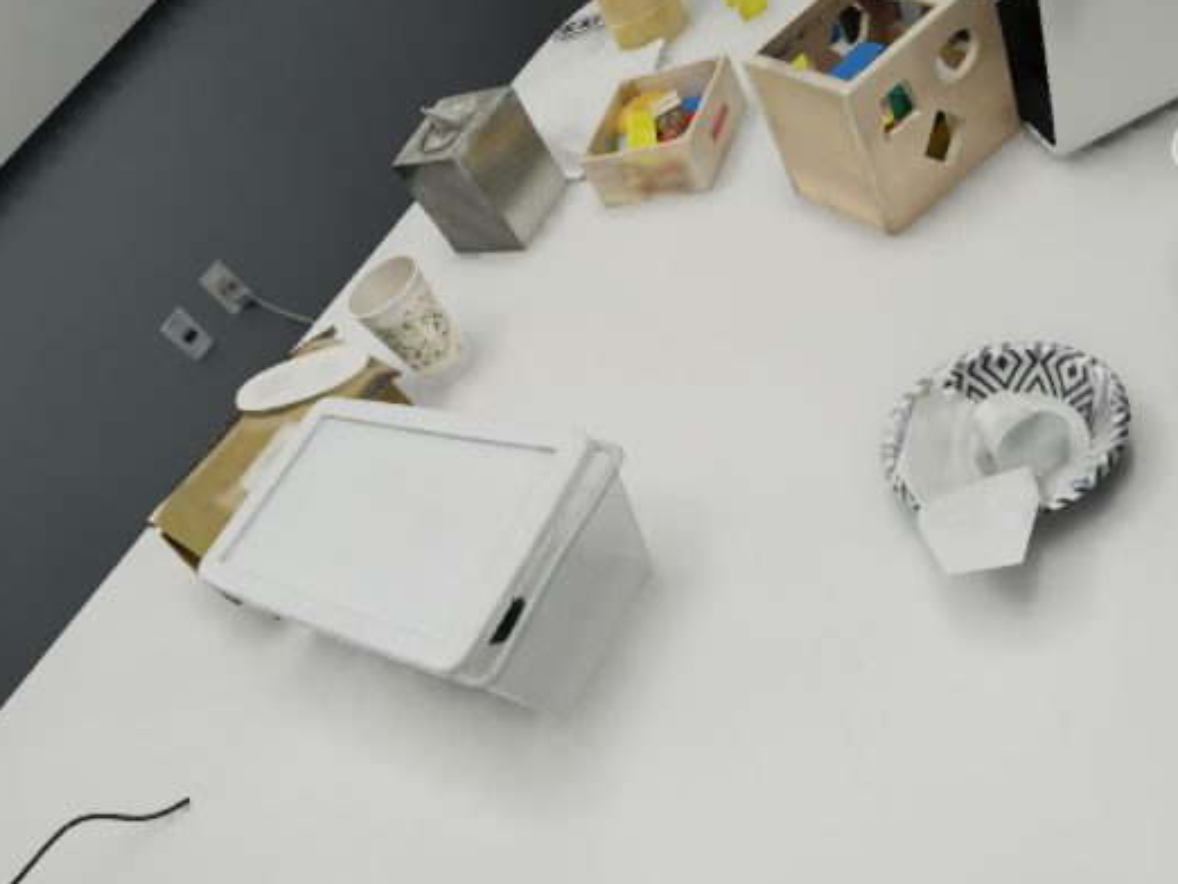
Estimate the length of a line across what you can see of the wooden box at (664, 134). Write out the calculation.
Physical size ≈ 17.5 cm
Edge pixels: (580, 156), (744, 115)
Size in the image = √((744 − 580)² + (156 − 115)²) = 169 px
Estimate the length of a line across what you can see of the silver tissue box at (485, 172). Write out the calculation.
Physical size ≈ 15.2 cm
Edge pixels: (428, 216), (539, 133)
Size in the image = √((539 − 428)² + (216 − 133)²) = 139 px
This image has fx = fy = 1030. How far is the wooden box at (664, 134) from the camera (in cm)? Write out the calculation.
Distance from the camera = focal length × physical size / size in the image = 1030 × 17.5 / 169 = 106.7 cm
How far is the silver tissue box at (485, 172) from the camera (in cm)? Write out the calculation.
Distance from the camera = focal length × physical size / size in the image = 1030 × 15.2 / 139 = 112.6 cm
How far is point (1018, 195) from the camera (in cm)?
82.0
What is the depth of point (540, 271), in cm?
109.9
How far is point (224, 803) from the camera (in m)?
0.886
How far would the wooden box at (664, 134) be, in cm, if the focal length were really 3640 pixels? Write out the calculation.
Distance from the camera = focal length × physical size / size in the image = 3640 × 17.5 / 169 = 376.9 cm
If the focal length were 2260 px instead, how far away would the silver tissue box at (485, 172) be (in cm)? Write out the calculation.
Distance from the camera = focal length × physical size / size in the image = 2260 × 15.2 / 139 = 247.1 cm
